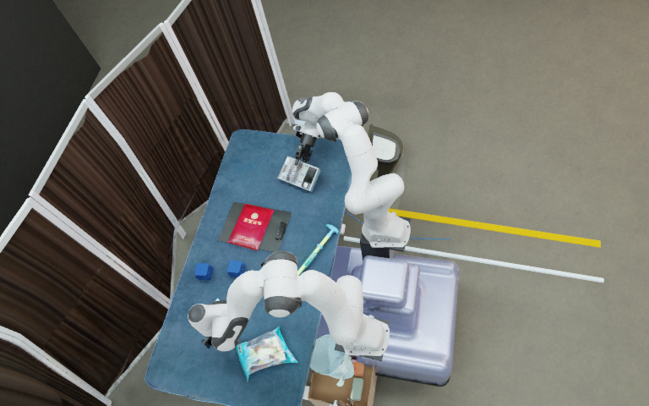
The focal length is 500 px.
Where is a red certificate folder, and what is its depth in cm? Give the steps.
Position in the image: (253, 216)
Endpoints: (242, 246), (259, 206)
Span in pixels = sqrt((259 - 242)^2 + (246 - 206)^2) = 43 px
True span: about 22.3 cm
Distance from the camera = focal length * true span / span in pixels = 500 * 22.3 / 43 = 259.3 cm
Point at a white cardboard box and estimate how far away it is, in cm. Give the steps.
Position in the image: (288, 172)
Endpoints: (282, 166), (316, 180)
Span in pixels = sqrt((316 - 282)^2 + (180 - 166)^2) = 37 px
True span: about 19.4 cm
Distance from the camera = focal length * true span / span in pixels = 500 * 19.4 / 37 = 262.2 cm
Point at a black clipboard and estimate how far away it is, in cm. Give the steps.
Position in the image: (279, 231)
Endpoints: (268, 251), (281, 210)
Span in pixels = sqrt((281 - 268)^2 + (251 - 210)^2) = 43 px
True span: about 21.7 cm
Distance from the camera = focal length * true span / span in pixels = 500 * 21.7 / 43 = 252.3 cm
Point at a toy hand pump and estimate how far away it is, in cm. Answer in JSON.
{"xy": [313, 255], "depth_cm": 230.0}
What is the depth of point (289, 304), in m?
1.561
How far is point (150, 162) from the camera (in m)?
2.566
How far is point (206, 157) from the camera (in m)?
2.903
